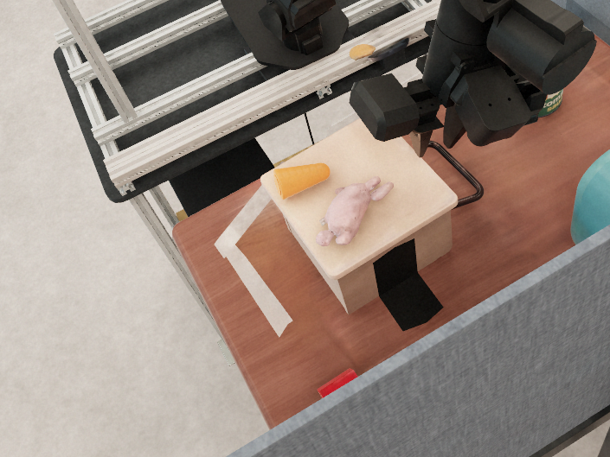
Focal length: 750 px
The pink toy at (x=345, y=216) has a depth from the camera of 71.9 cm.
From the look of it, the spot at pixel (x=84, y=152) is 196.5 cm from the camera.
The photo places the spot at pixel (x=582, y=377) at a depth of 69.5 cm.
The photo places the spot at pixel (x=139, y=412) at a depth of 154.5 cm.
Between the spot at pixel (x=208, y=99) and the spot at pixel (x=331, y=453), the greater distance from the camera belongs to the spot at pixel (x=208, y=99).
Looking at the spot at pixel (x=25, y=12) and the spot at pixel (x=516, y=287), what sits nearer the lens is the spot at pixel (x=516, y=287).
